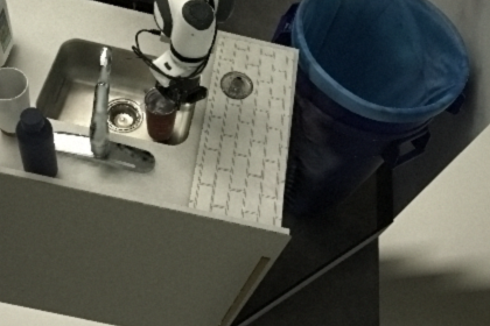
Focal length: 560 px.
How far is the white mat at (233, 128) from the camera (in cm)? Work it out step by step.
Physical size ≈ 22.0 cm
Opposite edges: (203, 123), (288, 138)
Size in pixels = √((288 - 203)² + (138 - 123)²) = 86 px
Depth = focal length · physical size / size in pixels = 560 · 22.0 / 86 = 143.3 cm
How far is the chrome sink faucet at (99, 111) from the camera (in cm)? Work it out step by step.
Physical size ≈ 14.4 cm
Opposite edges: (99, 81), (99, 146)
Size in pixels = 146 - 81 = 65 px
Depth = focal length · physical size / size in pixels = 560 · 14.4 / 65 = 124.1 cm
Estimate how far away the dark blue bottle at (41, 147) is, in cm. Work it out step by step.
Physical size ≈ 6.8 cm
Opposite edges: (20, 151), (54, 146)
Size in pixels = √((54 - 20)² + (151 - 146)²) = 34 px
Depth = focal length · physical size / size in pixels = 560 · 6.8 / 34 = 112.0 cm
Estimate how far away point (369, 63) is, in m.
2.163
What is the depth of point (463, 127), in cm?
181.4
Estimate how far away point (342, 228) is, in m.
2.318
